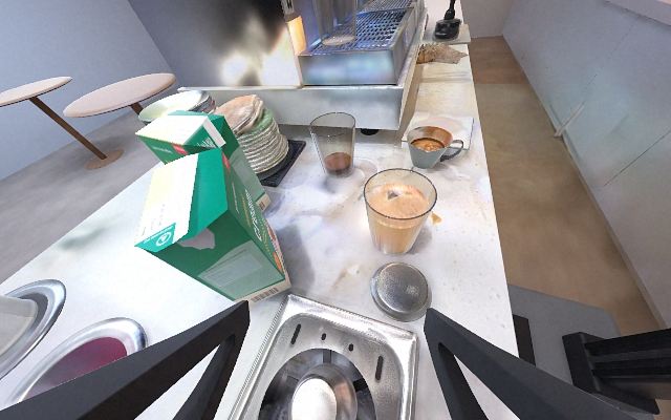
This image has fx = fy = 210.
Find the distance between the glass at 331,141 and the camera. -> 320 mm, roughly.
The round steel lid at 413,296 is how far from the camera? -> It's roughly 230 mm from the lens.
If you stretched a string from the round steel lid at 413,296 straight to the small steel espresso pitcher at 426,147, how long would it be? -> roughly 262 mm
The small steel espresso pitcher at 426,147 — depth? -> Roughly 369 mm from the viewpoint.
